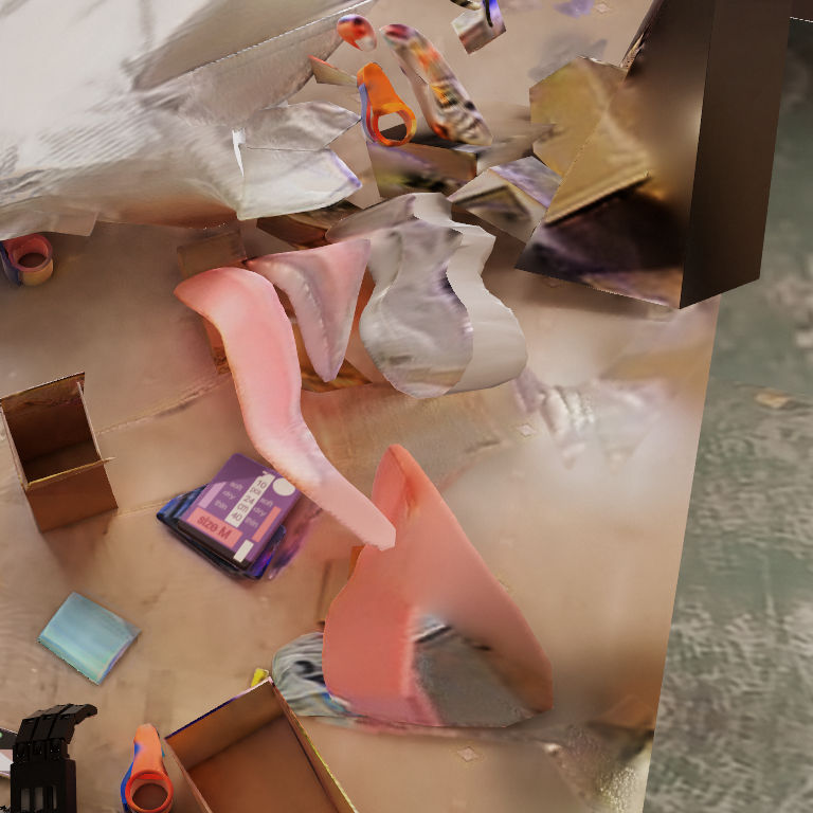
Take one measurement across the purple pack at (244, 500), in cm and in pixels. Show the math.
Physical size ≈ 19.4 cm
Edges: (209, 551), (267, 468)
Apparent size = √((267 - 209)² + (551 - 468)²) = 101 px
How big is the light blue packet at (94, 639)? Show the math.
Physical size ≈ 14.7 cm
Edges: (57, 611), (120, 658)
Apparent size = √((120 - 57)² + (658 - 611)²) = 79 px
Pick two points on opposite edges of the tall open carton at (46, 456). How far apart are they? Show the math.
Physical size ≈ 14.9 cm
Edges: (15, 467), (96, 440)
Apparent size = √((96 - 15)² + (467 - 440)²) = 85 px
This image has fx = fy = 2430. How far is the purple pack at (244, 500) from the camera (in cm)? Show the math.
Depth = focal length × physical size / apparent size = 2430 × 19.4 / 101 = 466.8 cm
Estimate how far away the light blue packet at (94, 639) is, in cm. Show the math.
Depth = focal length × physical size / apparent size = 2430 × 14.7 / 79 = 452.2 cm
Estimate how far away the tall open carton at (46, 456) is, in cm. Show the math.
Depth = focal length × physical size / apparent size = 2430 × 14.9 / 85 = 426.0 cm
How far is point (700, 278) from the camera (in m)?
4.735
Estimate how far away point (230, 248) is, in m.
4.661
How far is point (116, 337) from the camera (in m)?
4.651
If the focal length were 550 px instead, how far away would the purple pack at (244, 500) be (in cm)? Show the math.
Depth = focal length × physical size / apparent size = 550 × 19.4 / 101 = 105.6 cm
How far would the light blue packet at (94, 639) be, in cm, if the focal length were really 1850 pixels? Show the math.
Depth = focal length × physical size / apparent size = 1850 × 14.7 / 79 = 344.2 cm
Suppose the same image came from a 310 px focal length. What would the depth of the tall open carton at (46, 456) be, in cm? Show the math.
Depth = focal length × physical size / apparent size = 310 × 14.9 / 85 = 54.3 cm
